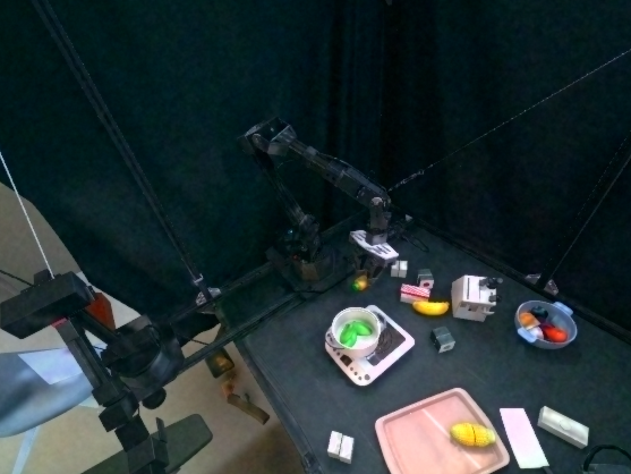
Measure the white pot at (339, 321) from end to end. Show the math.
True size ≈ 12.1 cm
Edges: (344, 354), (366, 309)
Size in pixels = sqrt((366 - 344)^2 + (354 - 309)^2) = 50 px
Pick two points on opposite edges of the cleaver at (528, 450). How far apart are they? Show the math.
True size ≈ 5.4 cm
Edges: (515, 456), (540, 445)
Size in pixels = sqrt((540 - 515)^2 + (456 - 445)^2) = 27 px
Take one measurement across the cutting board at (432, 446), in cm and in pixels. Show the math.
True size ≈ 22.8 cm
Edges: (387, 467), (490, 421)
Size in pixels = sqrt((490 - 387)^2 + (467 - 421)^2) = 113 px
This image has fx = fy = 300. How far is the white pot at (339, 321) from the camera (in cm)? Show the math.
Depth = focal length * true size / size in pixels = 300 * 12.1 / 50 = 72.6 cm
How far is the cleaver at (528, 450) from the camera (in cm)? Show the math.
Depth = focal length * true size / size in pixels = 300 * 5.4 / 27 = 60.0 cm
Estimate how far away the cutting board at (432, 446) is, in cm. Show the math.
Depth = focal length * true size / size in pixels = 300 * 22.8 / 113 = 60.5 cm
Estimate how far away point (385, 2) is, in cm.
77.5
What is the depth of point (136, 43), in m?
0.53
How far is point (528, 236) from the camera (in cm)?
79.0
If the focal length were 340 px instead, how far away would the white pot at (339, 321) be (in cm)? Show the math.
Depth = focal length * true size / size in pixels = 340 * 12.1 / 50 = 82.3 cm
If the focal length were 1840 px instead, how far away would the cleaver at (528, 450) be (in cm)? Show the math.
Depth = focal length * true size / size in pixels = 1840 * 5.4 / 27 = 368.0 cm
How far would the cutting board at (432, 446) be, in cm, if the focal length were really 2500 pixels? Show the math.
Depth = focal length * true size / size in pixels = 2500 * 22.8 / 113 = 504.4 cm
